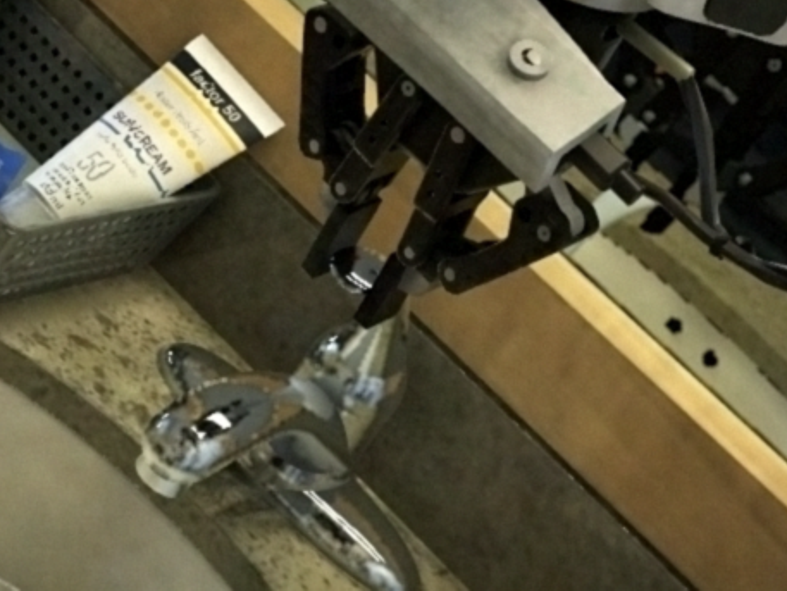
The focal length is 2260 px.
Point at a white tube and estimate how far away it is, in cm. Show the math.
Location: (202, 111)
Endpoints: (114, 106), (180, 187)
Span in pixels = √((180 - 114)² + (187 - 106)²) = 104 px
Actual span ≈ 4.9 cm
Distance from the camera = focal length · actual span / span in pixels = 2260 · 4.9 / 104 = 106.5 cm
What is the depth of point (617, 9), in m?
0.749
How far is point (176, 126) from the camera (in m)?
1.019
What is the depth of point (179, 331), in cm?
104.8
